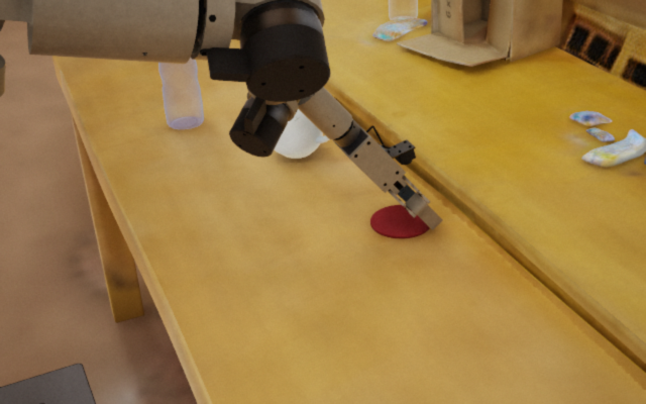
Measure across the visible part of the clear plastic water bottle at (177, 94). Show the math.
Actual size ≈ 6.7 cm
Edge pixels: (163, 97), (200, 91)
Size in the image = √((200 − 163)² + (97 − 91)²) = 37 px
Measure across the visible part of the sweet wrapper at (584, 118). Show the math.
Actual size ≈ 6.5 cm
Edge pixels: (569, 118), (609, 118)
Size in the image = 609 − 569 = 40 px
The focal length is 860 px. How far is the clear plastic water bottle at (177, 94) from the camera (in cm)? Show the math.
Distance = focal length × actual size / size in the image = 860 × 6.7 / 37 = 155.7 cm
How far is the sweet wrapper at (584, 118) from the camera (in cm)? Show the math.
Distance = focal length × actual size / size in the image = 860 × 6.5 / 40 = 139.8 cm
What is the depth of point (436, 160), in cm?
129.2
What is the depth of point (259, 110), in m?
0.994
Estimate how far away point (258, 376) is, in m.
0.972
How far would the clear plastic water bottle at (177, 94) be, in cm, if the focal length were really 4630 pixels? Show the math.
Distance = focal length × actual size / size in the image = 4630 × 6.7 / 37 = 838.4 cm
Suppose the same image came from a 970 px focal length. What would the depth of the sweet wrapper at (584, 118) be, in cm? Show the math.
Distance = focal length × actual size / size in the image = 970 × 6.5 / 40 = 157.6 cm
